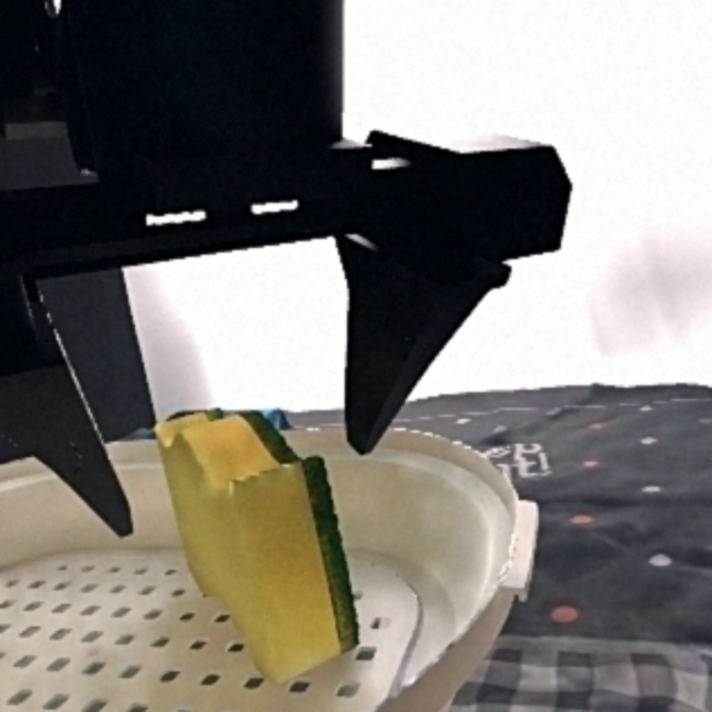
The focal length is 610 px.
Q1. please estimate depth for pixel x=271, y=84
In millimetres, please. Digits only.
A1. 120

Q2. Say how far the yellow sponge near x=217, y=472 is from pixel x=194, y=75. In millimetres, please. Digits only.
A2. 114

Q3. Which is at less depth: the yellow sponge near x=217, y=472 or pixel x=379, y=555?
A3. yellow sponge near x=217, y=472

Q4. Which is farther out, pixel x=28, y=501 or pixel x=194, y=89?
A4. pixel x=28, y=501

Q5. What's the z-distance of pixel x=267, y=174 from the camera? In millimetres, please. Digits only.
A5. 127

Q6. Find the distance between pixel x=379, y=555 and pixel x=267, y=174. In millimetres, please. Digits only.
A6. 182

